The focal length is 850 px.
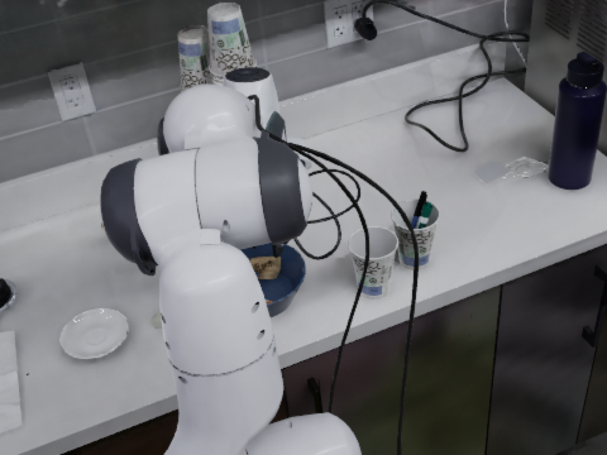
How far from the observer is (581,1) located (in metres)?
1.775

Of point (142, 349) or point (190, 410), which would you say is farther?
point (142, 349)

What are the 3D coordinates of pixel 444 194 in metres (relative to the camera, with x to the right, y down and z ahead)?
(0.297, -0.070, 1.785)

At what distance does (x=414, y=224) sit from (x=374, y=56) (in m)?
0.532

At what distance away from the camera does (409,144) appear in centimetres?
193.3

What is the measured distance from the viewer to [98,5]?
5.347 ft

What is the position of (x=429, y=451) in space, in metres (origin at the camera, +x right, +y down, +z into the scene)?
(0.279, 0.497, 1.879)

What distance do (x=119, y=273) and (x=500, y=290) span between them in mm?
743

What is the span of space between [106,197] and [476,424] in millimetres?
1281

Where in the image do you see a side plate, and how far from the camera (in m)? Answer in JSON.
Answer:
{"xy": [82, 339], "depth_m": 1.534}

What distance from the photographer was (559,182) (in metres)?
1.757

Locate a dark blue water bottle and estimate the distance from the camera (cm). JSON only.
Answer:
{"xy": [568, 137], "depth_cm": 168.1}

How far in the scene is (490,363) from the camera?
1.778 metres

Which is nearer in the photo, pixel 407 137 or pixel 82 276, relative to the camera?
pixel 82 276

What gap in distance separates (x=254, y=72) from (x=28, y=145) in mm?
666

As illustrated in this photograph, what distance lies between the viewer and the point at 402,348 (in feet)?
5.320

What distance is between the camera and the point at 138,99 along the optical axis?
1.778 metres

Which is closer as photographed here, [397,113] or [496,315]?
[496,315]

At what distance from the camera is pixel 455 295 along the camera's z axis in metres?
1.581
